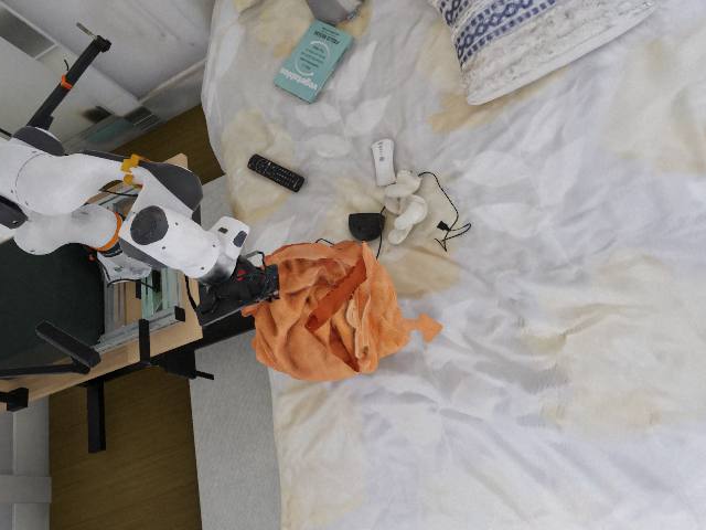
Depth reading at the cream plush toy @ x=405, y=181? Measure in m. Number only.
1.69
How much distance separates the camera from the teal book @ x=312, y=61? Measure in m. Number only.
2.01
In this picture, how far from the camera is the orange cloth @ x=293, y=346? Measure in m. Number only.
1.37
Determine the distance from the cream plush toy @ x=405, y=181 to the black tv remote @ x=279, y=172. Measure in m. Number only.
0.42
What depth would a depth sensor at the camera report for point x=445, y=338? Measure in m. Number only.
1.55
Give me the depth of the black tv remote @ x=279, y=172. Measure in m. Number only.
1.92
At what distance from the camera does point x=603, y=448 appear? Measure in m. Number only.
1.30
how about point x=556, y=375, is it farther than 0.84 m from the camera
Yes
